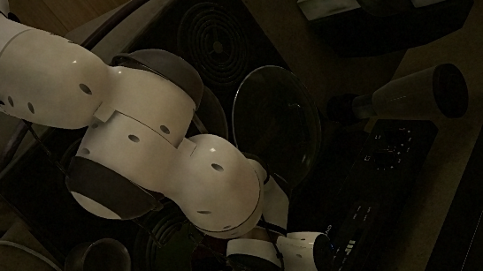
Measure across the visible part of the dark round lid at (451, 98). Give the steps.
Actual span ≈ 13.4 cm
Opposite edges: (444, 63), (455, 118)
Span in the image = √((455 − 444)² + (118 − 63)²) = 56 px
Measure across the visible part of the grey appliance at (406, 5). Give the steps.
Actual span ≈ 44.7 cm
Opposite edges: (299, 5), (472, 5)
Span in the image = 472 − 299 = 173 px
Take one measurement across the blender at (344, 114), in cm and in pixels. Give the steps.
Actual span ≈ 8.9 cm
Opposite edges: (341, 94), (347, 126)
Span in the image = √((347 − 341)² + (126 − 94)²) = 33 px
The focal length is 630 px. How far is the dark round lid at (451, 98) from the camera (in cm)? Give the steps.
Depth = focal length × actual span ÷ span in the image = 630 × 13.4 ÷ 56 = 150.8 cm
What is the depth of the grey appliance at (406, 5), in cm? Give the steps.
Depth = focal length × actual span ÷ span in the image = 630 × 44.7 ÷ 173 = 162.8 cm
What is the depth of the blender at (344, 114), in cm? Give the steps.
Depth = focal length × actual span ÷ span in the image = 630 × 8.9 ÷ 33 = 169.9 cm
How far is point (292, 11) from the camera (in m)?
1.765
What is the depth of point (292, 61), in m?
1.733
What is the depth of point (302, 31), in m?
1.781
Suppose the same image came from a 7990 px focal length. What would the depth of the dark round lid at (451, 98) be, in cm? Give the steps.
Depth = focal length × actual span ÷ span in the image = 7990 × 13.4 ÷ 56 = 1911.9 cm
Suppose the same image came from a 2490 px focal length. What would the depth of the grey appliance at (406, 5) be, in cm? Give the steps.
Depth = focal length × actual span ÷ span in the image = 2490 × 44.7 ÷ 173 = 643.4 cm
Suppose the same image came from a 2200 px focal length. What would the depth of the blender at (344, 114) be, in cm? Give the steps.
Depth = focal length × actual span ÷ span in the image = 2200 × 8.9 ÷ 33 = 593.3 cm
